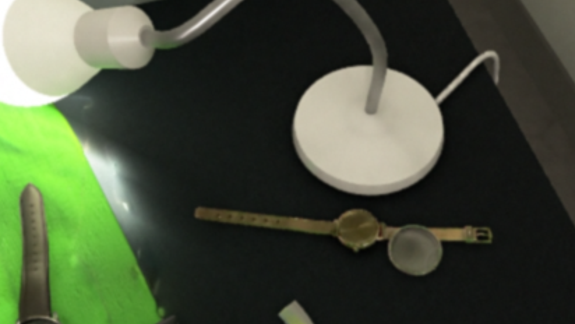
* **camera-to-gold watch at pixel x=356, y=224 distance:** 547 millimetres
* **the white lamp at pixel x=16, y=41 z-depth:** 497 millimetres
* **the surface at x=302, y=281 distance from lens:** 530 millimetres
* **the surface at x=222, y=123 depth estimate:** 610 millimetres
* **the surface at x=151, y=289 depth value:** 531 millimetres
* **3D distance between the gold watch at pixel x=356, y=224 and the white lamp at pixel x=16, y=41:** 256 millimetres
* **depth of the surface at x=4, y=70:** 507 millimetres
